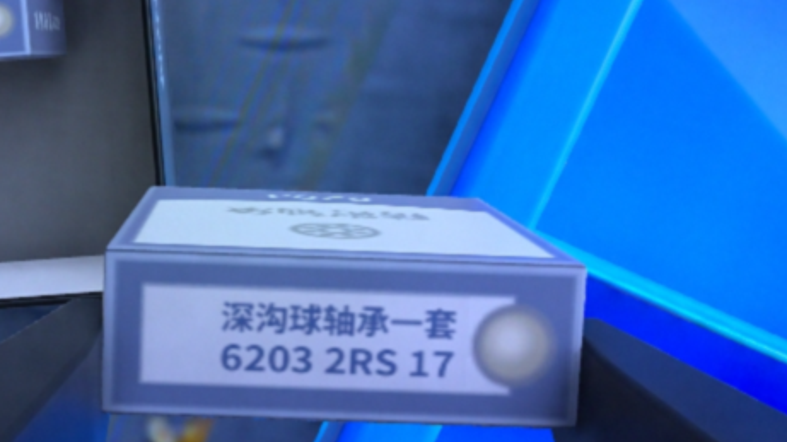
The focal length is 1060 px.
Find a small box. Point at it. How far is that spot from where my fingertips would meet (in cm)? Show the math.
Where the fingertips would meet: pixel (313, 357), depth: about 11.0 cm
Small box: pixel (388, 313), depth: about 9.8 cm
Ahead = object depth - fingertip depth = 9.8 - 11.0 = -1.2 cm
Right of the fingertips: about 0.6 cm
Down from the fingertips: about -0.6 cm
Straight-line distance = sqrt(ahead^2 + right^2 + down^2) = sqrt((-1.2)^2 + 0.6^2 + (-0.6)^2) = 1.5 cm
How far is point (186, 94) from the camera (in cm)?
27.3
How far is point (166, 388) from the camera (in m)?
0.099
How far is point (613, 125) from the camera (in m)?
0.270
